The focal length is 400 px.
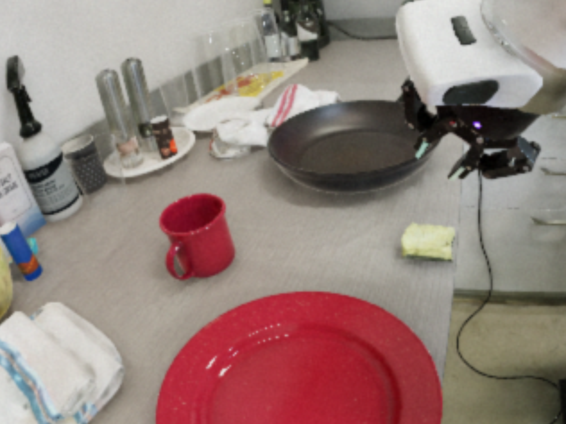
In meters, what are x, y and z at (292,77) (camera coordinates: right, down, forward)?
(0.026, -0.429, 1.230)

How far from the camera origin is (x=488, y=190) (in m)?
1.114

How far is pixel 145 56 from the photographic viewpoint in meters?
0.986

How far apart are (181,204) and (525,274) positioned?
1256mm

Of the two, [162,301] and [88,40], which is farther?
[88,40]

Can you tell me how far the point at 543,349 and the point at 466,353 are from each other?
0.291m

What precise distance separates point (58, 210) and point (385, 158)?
626 mm

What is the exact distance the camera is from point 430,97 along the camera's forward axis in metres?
0.193

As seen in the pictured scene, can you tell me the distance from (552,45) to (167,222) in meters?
0.478

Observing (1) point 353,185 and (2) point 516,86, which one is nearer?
(2) point 516,86

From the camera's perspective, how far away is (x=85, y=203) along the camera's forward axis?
0.754 meters

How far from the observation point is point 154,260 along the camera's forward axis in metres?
0.571

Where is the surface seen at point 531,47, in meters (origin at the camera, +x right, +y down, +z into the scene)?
(0.123, -0.080, 0.159)

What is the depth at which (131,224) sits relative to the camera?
0.661 meters

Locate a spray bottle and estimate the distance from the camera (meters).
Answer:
(49, 183), 0.665 meters

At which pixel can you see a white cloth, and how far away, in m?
(18,362), 0.356 m

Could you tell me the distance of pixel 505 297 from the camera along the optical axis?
1.396 m

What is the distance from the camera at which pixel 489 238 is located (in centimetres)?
121.7

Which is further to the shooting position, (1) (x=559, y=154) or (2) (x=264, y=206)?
(1) (x=559, y=154)

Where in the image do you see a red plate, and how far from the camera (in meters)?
(360, 412), 0.327 meters
